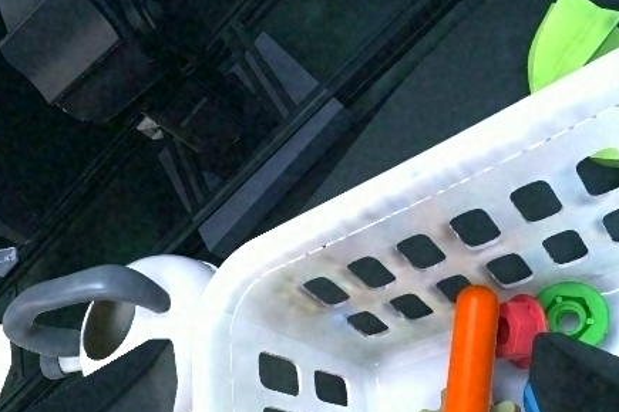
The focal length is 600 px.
**fingers to the spot at (373, 17) how far
Give it in cm.**
39.5 cm

**Which direction along the image's vertical axis must the gripper shift to point at the spot at (337, 9)?**
Up

**How far forward of the tool tip is the spot at (337, 9), along the tool axis, in cm?**
42.2 cm

